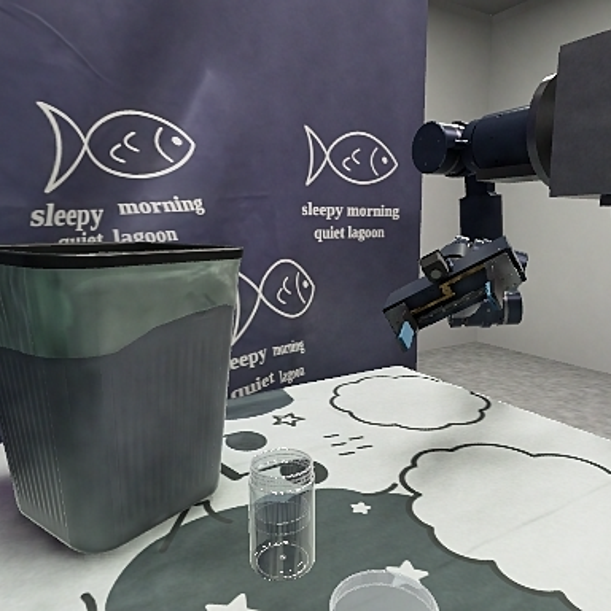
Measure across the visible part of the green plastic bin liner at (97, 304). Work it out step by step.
True size ≈ 7.3 cm
Edges: (97, 268), (98, 356)
Apparent size = √((98 - 97)² + (356 - 268)²) = 88 px
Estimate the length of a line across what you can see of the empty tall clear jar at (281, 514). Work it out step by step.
True size ≈ 5.6 cm
Edges: (249, 514), (314, 514)
Apparent size = 314 - 249 = 65 px
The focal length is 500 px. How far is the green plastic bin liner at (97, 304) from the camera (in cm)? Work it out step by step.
Distance from the camera = focal length × true size / apparent size = 500 × 7.3 / 88 = 41.5 cm
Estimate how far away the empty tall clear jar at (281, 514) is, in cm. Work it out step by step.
Distance from the camera = focal length × true size / apparent size = 500 × 5.6 / 65 = 43.1 cm
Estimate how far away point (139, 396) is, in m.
0.46
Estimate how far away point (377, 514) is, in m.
0.53
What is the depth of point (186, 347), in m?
0.49
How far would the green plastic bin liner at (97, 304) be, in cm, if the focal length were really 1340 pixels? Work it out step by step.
Distance from the camera = focal length × true size / apparent size = 1340 × 7.3 / 88 = 111.2 cm
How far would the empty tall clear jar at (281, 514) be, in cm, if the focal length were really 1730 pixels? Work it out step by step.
Distance from the camera = focal length × true size / apparent size = 1730 × 5.6 / 65 = 149.0 cm
